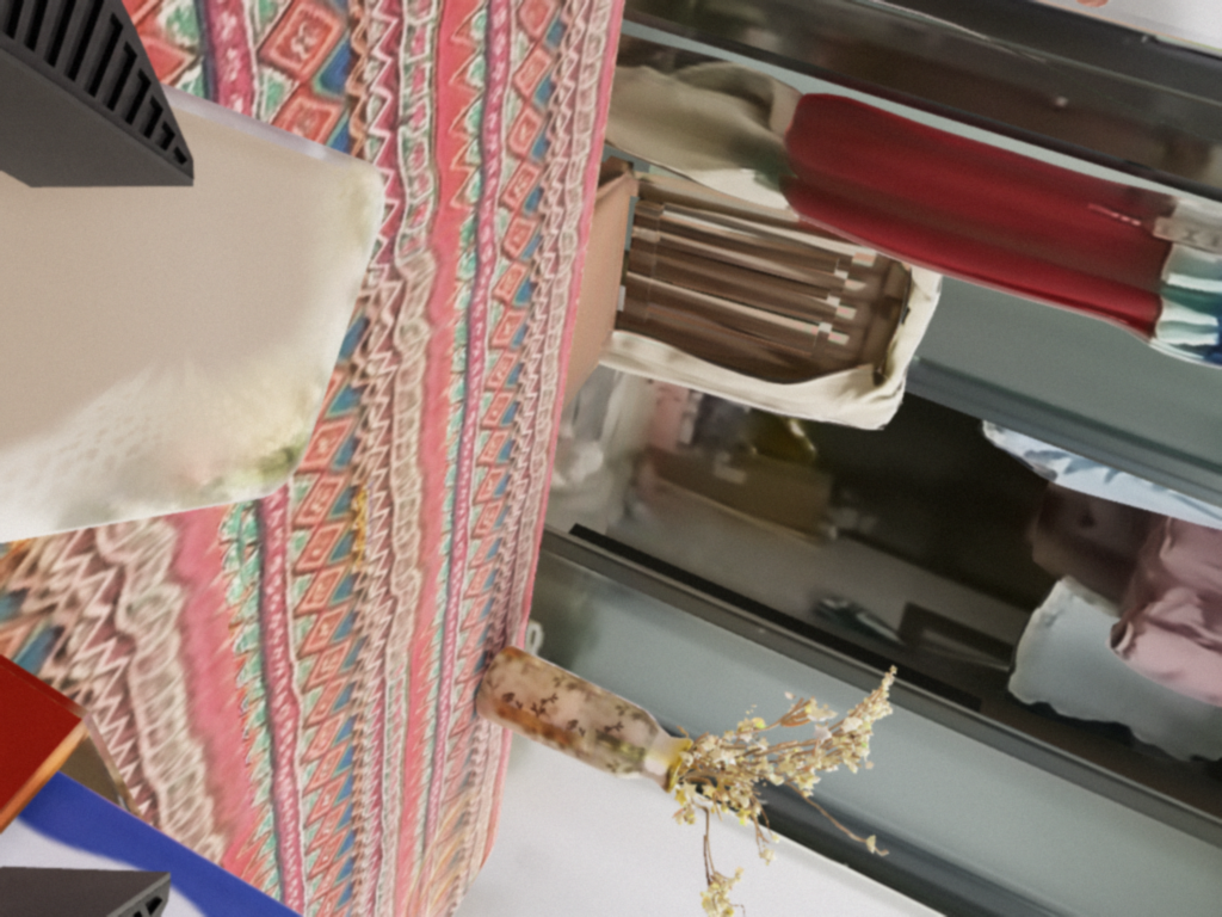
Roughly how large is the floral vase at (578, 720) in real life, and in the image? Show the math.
Physical span ≈ 18.7 cm
Opposite edges: (485, 674), (677, 769)
Apparent span = sqrt((677 - 485)^2 + (769 - 674)^2) = 214 px
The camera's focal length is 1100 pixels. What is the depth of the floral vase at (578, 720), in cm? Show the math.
Depth = focal length * physical span / apparent span = 1100 * 18.7 / 214 = 96.1 cm
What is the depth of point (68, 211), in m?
0.217
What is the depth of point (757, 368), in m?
1.907
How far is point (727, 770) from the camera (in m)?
0.971
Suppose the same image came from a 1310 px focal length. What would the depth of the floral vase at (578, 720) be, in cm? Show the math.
Depth = focal length * physical span / apparent span = 1310 * 18.7 / 214 = 114.5 cm
